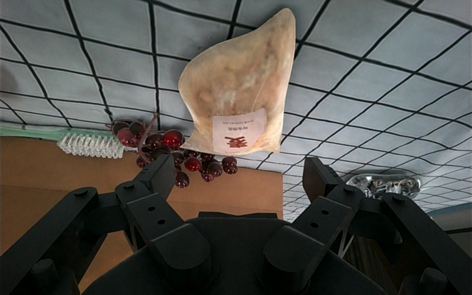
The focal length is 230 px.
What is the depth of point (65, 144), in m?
0.243
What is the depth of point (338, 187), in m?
0.105
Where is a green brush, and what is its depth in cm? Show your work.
Pixel: (76, 139)
Opposite edges: (63, 150), (65, 127)
Size in pixels = sqrt((65 - 63)^2 + (150 - 127)^2) = 23 px
True size ≈ 2.7 cm
Distance = focal length * true size / size in pixels = 230 * 2.7 / 23 = 27.0 cm
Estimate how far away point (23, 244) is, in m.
0.071
